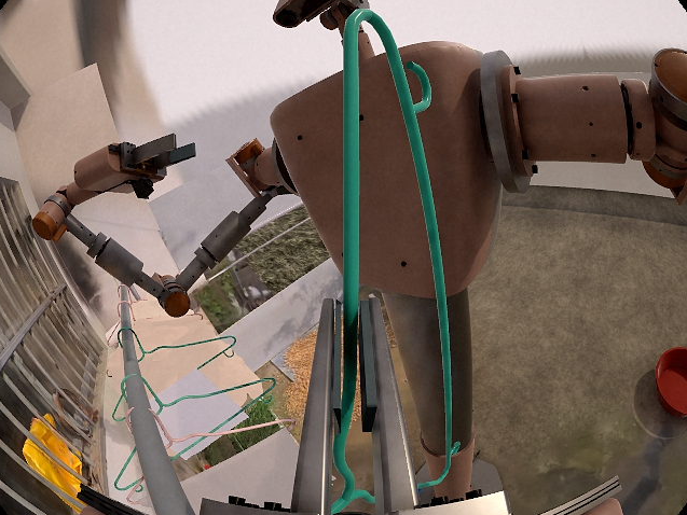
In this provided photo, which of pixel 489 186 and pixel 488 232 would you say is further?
pixel 488 232

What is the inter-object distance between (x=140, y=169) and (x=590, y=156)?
1.838 feet

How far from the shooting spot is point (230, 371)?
100.7 cm

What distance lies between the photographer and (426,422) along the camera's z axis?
631 millimetres

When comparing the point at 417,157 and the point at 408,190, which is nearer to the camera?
the point at 417,157

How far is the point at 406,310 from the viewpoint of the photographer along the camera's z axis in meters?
0.457

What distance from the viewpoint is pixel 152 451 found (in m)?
0.228

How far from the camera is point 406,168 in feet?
0.933

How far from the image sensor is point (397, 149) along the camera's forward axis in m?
0.277

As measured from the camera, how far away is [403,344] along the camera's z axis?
1.683 ft

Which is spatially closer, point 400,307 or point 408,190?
point 408,190

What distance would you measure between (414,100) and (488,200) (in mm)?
152

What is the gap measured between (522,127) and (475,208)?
0.104 meters

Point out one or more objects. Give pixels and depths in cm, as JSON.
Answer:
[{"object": "metal drying rail", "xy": [168, 482], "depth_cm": 19.4}]

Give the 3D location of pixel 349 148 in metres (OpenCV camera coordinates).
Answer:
(0.002, -0.036, 0.092)

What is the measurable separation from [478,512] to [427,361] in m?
0.497

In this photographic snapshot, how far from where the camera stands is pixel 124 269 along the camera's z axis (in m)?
0.440

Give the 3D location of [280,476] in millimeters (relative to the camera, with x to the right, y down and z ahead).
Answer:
(-125, 440, 459)
